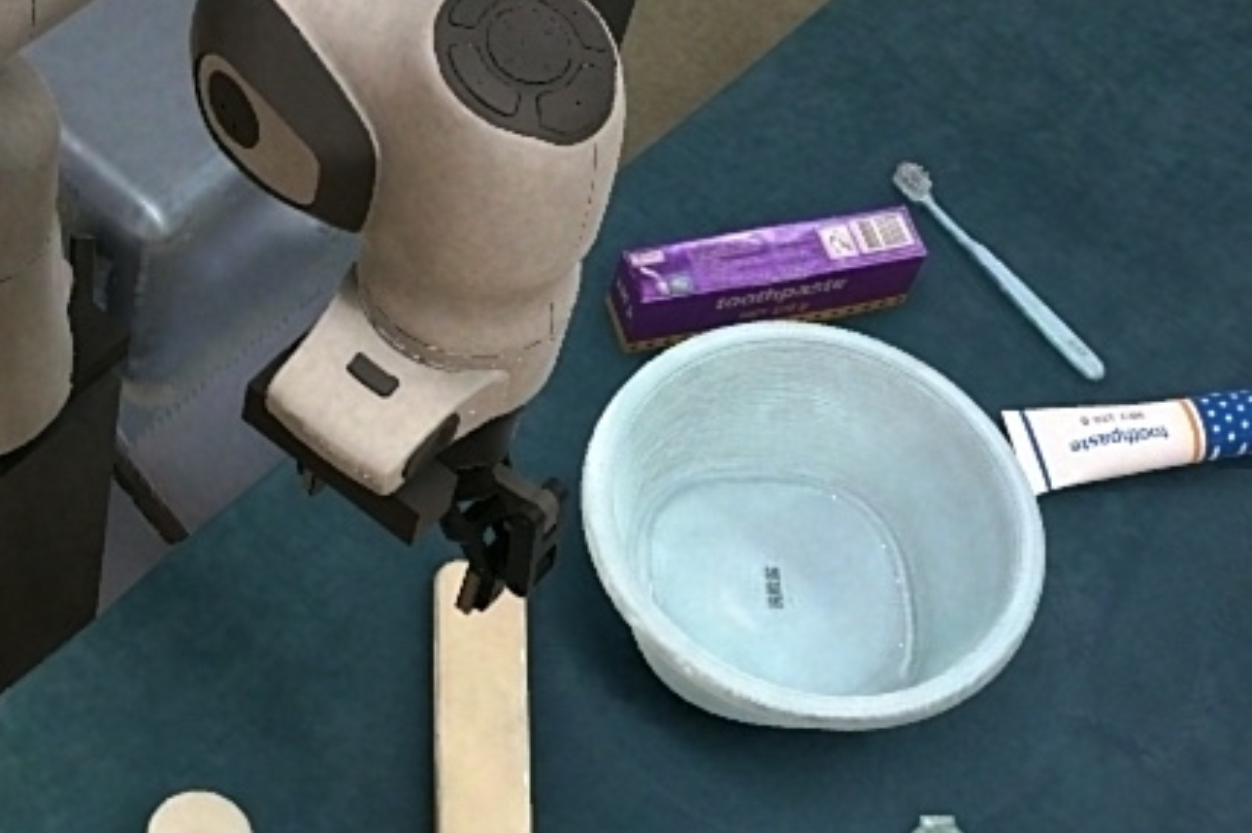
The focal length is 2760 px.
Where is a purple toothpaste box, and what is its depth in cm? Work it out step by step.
Position in the image: (837, 283)
Edges: (605, 305), (925, 251)
Size in the image = √((925 - 605)² + (305 - 251)²) = 325 px
Real size ≈ 19.5 cm
Distance from the camera = focal length × real size / size in the image = 2760 × 19.5 / 325 = 165.6 cm
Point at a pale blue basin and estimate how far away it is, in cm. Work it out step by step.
Position in the image: (805, 601)
Edges: (585, 525), (1041, 525)
Size in the image = 1041 - 585 = 456 px
Real size ≈ 25.7 cm
Distance from the camera = focal length × real size / size in the image = 2760 × 25.7 / 456 = 155.6 cm
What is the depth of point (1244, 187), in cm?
177.9
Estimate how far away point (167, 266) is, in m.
1.669
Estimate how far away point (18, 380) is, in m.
1.514
